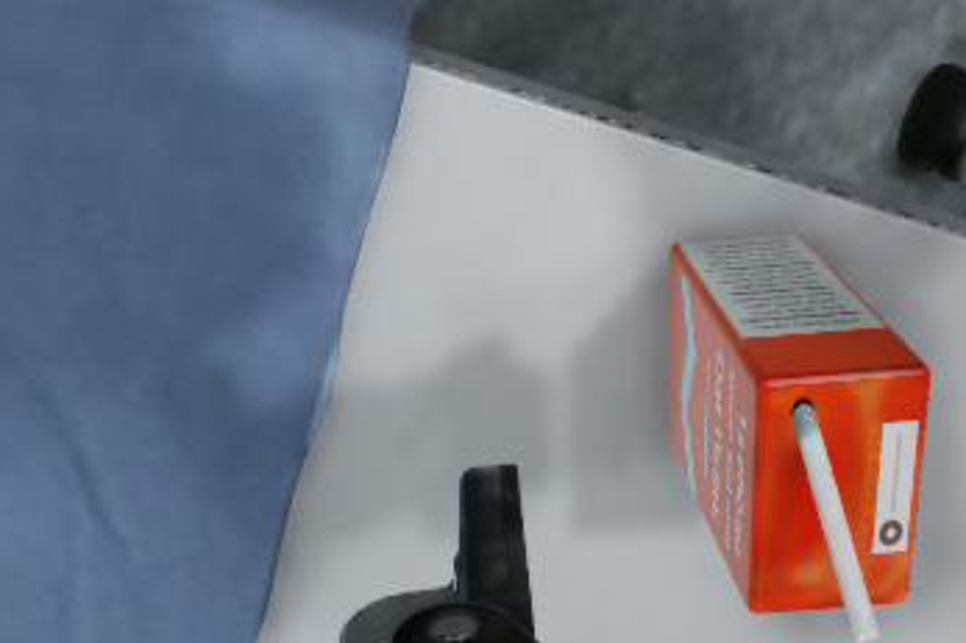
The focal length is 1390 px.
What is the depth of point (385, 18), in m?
0.303
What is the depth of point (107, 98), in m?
0.302
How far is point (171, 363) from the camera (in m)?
0.331
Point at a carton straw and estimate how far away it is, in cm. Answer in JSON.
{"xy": [822, 485], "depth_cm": 24.5}
